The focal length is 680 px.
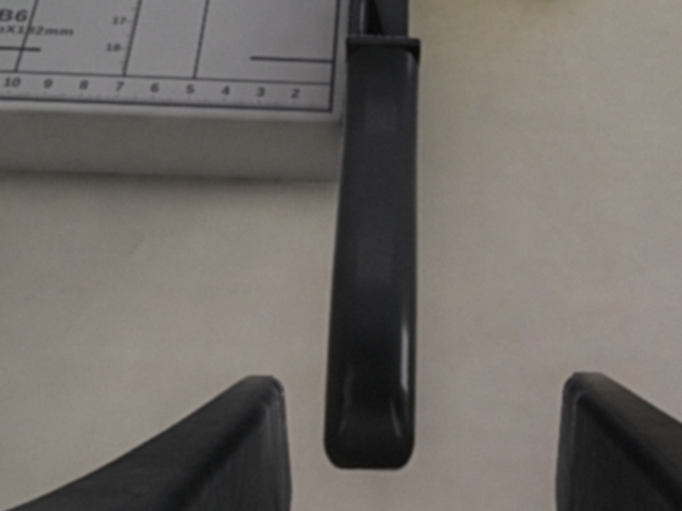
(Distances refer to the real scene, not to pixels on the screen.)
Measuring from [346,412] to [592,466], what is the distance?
0.06m

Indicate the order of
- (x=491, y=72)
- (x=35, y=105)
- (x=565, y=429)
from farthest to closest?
1. (x=491, y=72)
2. (x=35, y=105)
3. (x=565, y=429)

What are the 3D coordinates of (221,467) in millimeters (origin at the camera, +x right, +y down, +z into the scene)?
(-12, 22, 72)

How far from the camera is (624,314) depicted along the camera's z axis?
0.21 metres

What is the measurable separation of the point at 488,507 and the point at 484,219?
0.301 ft

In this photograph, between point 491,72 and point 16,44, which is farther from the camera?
point 491,72

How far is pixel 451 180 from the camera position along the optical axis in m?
0.23

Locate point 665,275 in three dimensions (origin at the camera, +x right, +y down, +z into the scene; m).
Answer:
(0.107, 0.007, 0.214)

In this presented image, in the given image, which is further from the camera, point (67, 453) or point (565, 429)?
point (67, 453)

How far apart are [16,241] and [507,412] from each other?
165mm

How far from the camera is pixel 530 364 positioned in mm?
205

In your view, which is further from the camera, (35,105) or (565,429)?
(35,105)

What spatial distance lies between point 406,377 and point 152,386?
4.03 inches

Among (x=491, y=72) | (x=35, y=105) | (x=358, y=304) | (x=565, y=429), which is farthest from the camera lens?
(x=491, y=72)

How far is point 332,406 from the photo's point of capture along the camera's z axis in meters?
0.14

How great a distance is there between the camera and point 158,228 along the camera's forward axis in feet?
0.76

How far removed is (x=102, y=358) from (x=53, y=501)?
6.25 inches

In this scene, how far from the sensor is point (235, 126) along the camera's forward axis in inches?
7.99

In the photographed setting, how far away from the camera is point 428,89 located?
0.814 ft

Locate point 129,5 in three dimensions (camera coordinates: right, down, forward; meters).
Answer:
(-0.064, -0.077, 0.216)

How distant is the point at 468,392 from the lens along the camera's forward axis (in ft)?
0.67

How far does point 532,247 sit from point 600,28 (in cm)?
10.1

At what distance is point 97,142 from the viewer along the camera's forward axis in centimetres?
21.7
